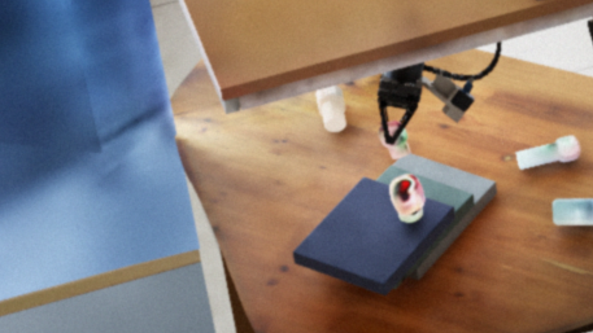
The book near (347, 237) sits 4.5 meters from the camera.
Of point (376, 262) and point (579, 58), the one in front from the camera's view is point (376, 262).
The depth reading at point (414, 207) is 4.4 meters.
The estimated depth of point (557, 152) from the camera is 4.6 meters.
